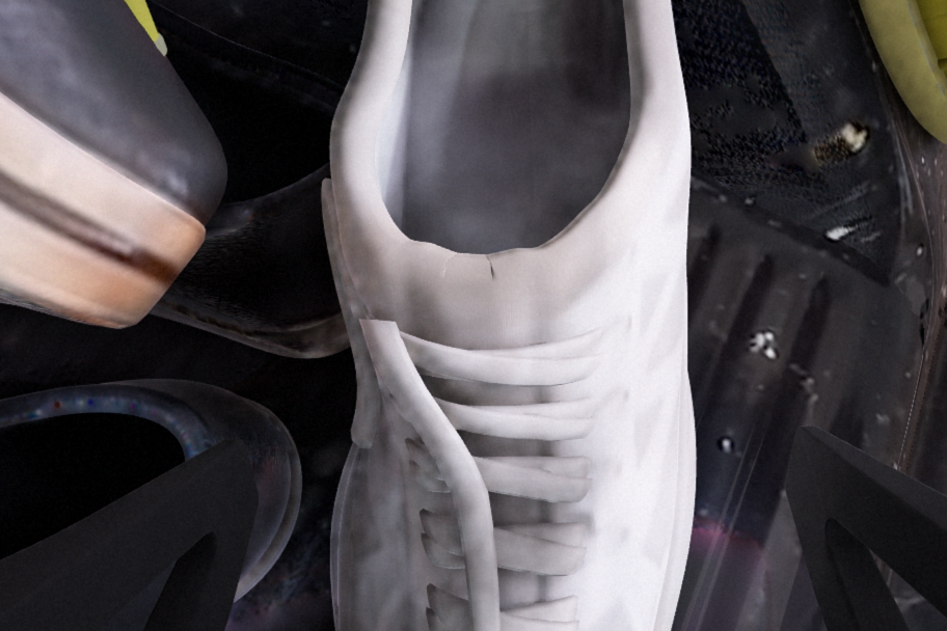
(1) Right or left: which way to slide the gripper toward pixel [673, 542]?
[1] right
[2] left
Solution: 1
(2) State the distance between the gripper fingertips and pixel [941, 402].
[1] 11.3 cm
[2] 22.4 cm
[3] 5.7 cm
[4] 44.6 cm
Solution: 2
(3) Tell me the sideways offset of pixel [255, 433] relative to the end effector.
[1] 6.1 cm to the right
[2] 6.1 cm to the left
Solution: 2
(4) Tool tip moves 7.2 cm along its heading. Still short of pixel [673, 542] afterwards?
[1] Yes
[2] No
Solution: 2
(5) How much does the wrist need to advance for the fingertips to be even with pixel [255, 433]?
[1] 5.8 cm
[2] 3.5 cm
Solution: 2
